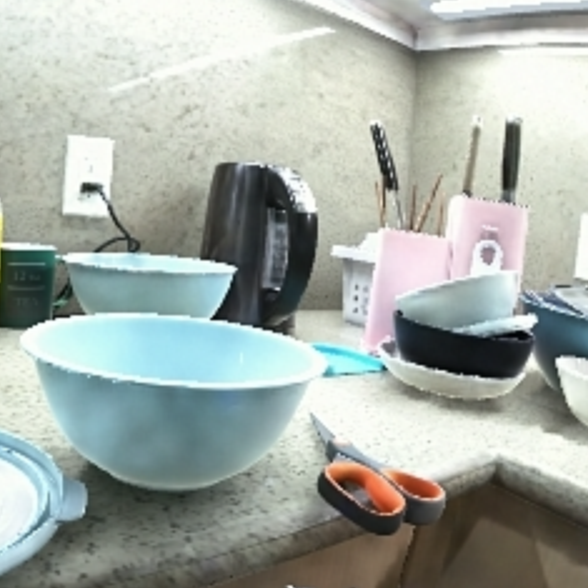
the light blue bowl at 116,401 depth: 27.7 cm
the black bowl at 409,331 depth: 63.8 cm
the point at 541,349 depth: 74.4 cm
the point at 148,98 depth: 86.9 cm
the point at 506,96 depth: 112.3 cm
